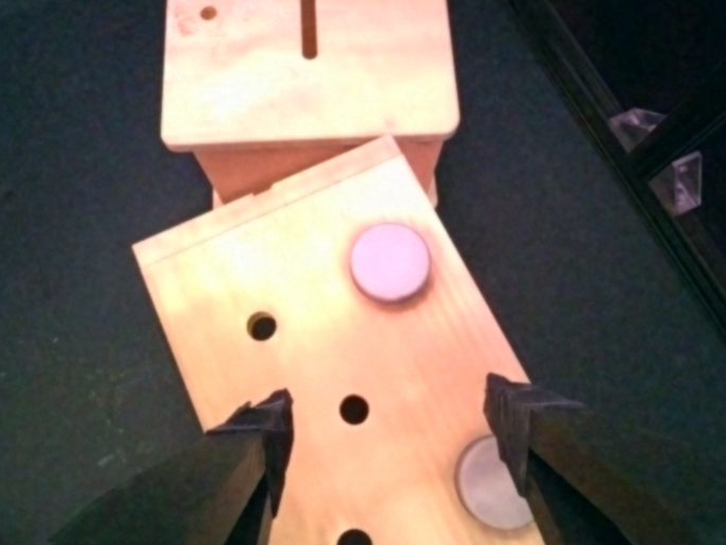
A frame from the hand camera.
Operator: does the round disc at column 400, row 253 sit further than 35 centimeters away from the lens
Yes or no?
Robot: no
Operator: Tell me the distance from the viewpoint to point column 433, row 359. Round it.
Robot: 22 centimeters
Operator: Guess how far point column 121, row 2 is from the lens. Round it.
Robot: 42 centimeters
